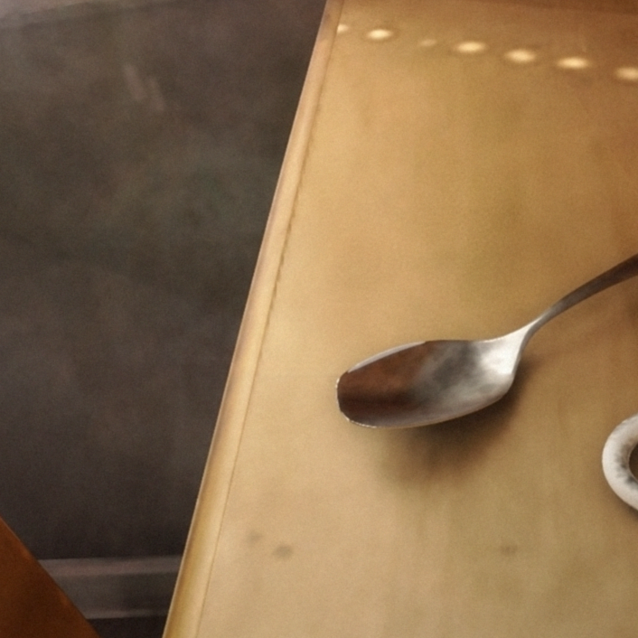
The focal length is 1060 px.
Is the steel spoon located at [430, 369] or is the white clothes hanger located at [622, 479] the farther one from the camera? Answer: steel spoon
how far away is the spot at [491, 370] from the camera in this shot
Give it in centimeters. Leave out the unit. Answer: 35.5
In this picture, how far from the camera is the spot at [19, 625], in centimeters? Leave out the unit. Answer: 38.4
Say the depth of the spot at [438, 355]. Give it in centimeters. Leave out the unit. Answer: 36.2
What's the straight distance from the steel spoon located at [430, 369] over to the white clothes hanger located at [622, 479], in centimeters? Leave out the unit. Answer: 8.1
How far from the spot at [520, 328] is the spot at [419, 351], in centimeters? Leave out the unit. Answer: 3.5
What's the distance from my viewpoint to the spot at [50, 628], in centimeters? Leave out the unit. Answer: 39.5
